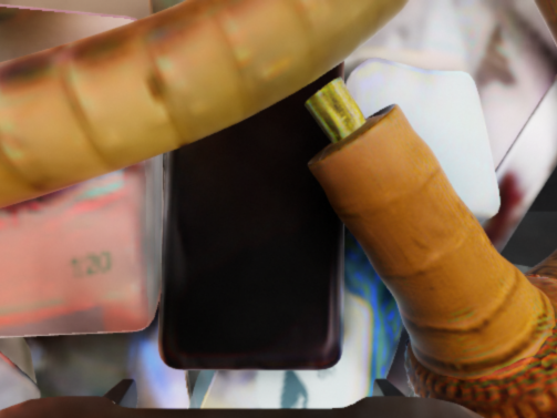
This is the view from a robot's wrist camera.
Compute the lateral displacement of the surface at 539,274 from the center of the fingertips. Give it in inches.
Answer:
right by 4.9 in
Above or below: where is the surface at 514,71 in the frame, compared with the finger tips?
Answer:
above
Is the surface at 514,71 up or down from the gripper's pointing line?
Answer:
up
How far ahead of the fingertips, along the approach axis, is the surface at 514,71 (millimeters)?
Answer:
96 mm
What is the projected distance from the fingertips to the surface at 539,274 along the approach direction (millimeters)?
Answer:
37 mm
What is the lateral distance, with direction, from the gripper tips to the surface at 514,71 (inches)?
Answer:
right by 5.3 in
